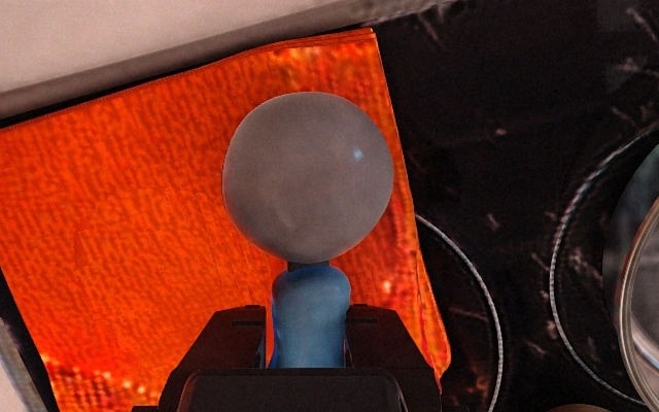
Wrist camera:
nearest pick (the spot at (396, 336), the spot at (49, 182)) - the spot at (396, 336)
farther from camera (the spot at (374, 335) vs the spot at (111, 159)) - the spot at (111, 159)
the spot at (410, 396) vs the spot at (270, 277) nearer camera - the spot at (410, 396)
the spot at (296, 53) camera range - 17 centimeters
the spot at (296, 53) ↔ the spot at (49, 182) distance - 7 centimeters
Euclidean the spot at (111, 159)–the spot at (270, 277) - 5 centimeters
